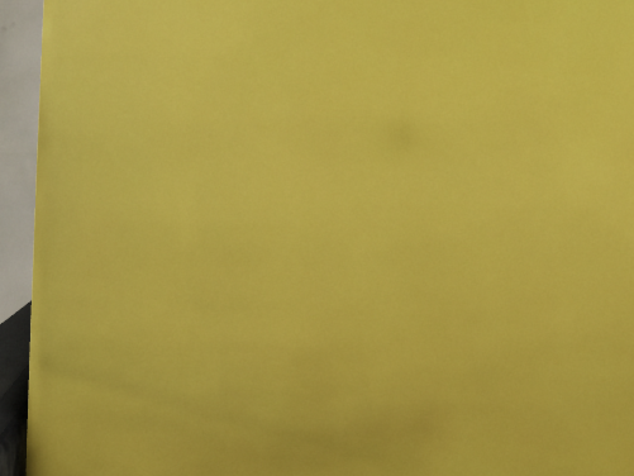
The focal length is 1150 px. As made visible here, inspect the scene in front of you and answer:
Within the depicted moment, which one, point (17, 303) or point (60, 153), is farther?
point (17, 303)

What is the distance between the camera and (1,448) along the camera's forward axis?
83 millimetres

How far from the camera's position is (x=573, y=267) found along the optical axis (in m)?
0.087

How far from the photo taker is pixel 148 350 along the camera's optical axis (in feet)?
0.286

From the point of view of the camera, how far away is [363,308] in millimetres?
87

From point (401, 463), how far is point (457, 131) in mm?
26

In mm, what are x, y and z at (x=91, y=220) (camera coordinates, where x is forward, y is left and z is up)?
(90, 17, 1)

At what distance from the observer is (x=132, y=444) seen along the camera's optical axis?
86mm

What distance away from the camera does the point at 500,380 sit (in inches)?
3.37

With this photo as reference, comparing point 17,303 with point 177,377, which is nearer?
point 177,377

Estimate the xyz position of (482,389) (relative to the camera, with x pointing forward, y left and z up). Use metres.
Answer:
(0.085, -0.012, -0.011)

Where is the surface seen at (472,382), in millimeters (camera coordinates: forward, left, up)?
(86, -12, -11)

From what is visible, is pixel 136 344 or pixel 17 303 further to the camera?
pixel 17 303

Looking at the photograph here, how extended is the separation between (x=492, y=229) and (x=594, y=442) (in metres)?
0.018

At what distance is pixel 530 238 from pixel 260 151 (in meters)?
0.022

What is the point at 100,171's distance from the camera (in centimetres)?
9.0

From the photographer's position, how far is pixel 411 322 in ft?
0.285

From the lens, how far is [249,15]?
0.092 metres
